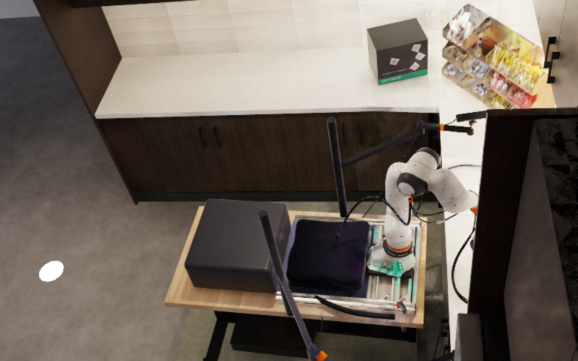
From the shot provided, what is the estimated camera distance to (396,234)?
104.50 inches

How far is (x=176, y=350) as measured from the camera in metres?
3.774

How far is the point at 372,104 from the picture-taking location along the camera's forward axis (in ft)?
12.118

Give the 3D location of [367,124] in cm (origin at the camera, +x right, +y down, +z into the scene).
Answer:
(46.8, -33.4, 381.3)

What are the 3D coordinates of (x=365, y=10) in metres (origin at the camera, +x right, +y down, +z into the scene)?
(0.463, -1.033, 3.882)

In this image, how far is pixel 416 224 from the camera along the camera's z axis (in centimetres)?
315.1

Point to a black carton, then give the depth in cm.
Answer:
(390, 43), 364.1 cm

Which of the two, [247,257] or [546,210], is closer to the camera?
[546,210]

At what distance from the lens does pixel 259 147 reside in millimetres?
4080

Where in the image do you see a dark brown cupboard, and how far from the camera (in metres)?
[247, 165], 4.216 metres

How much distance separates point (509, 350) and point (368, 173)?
8.355ft

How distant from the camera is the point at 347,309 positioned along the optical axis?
2857mm

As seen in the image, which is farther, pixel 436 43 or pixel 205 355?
pixel 436 43

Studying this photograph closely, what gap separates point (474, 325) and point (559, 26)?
1.424 m

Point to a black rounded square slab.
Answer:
(323,256)

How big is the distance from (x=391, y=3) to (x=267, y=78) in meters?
0.876

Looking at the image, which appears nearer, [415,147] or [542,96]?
[542,96]

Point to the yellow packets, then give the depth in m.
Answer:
(509,55), 3.238 m

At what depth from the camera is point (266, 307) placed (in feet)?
9.793

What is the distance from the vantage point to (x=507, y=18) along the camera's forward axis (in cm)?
379.9

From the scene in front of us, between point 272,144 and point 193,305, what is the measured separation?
4.378 feet
